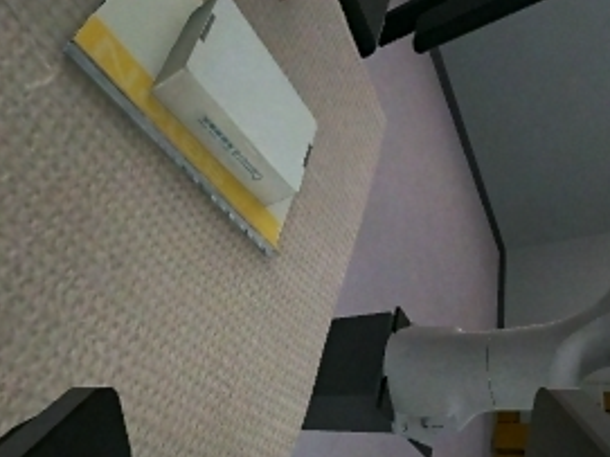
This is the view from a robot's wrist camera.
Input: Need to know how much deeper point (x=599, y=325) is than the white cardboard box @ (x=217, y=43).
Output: Around 8.8 cm
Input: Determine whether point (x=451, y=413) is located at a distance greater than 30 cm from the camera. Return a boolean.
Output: True
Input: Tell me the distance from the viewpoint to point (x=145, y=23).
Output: Around 36.8 cm
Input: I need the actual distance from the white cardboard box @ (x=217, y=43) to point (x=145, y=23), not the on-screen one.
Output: Around 5.2 cm
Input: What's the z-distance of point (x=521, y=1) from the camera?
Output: Around 121.7 cm
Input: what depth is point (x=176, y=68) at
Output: Around 33.9 cm
